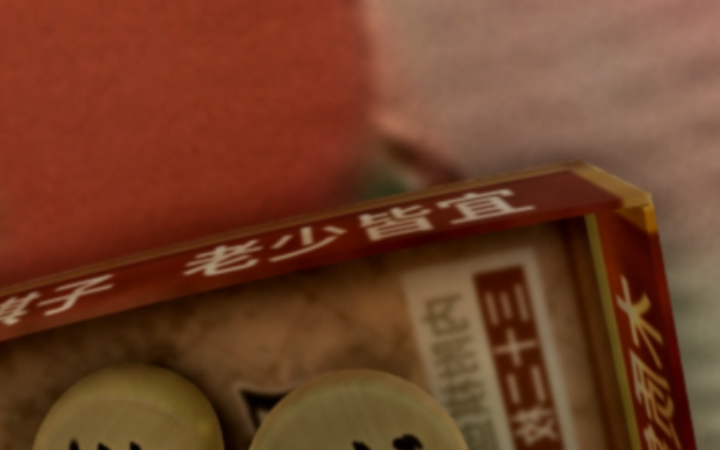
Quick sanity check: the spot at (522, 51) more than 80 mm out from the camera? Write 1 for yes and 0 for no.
1
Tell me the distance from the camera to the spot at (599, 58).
roughly 104 mm
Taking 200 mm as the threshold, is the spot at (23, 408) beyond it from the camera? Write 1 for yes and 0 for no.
0
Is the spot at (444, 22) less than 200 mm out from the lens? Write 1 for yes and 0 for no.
1
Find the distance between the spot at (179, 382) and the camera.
roughly 109 mm
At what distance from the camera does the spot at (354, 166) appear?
roughly 107 mm
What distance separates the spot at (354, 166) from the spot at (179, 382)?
roughly 40 mm
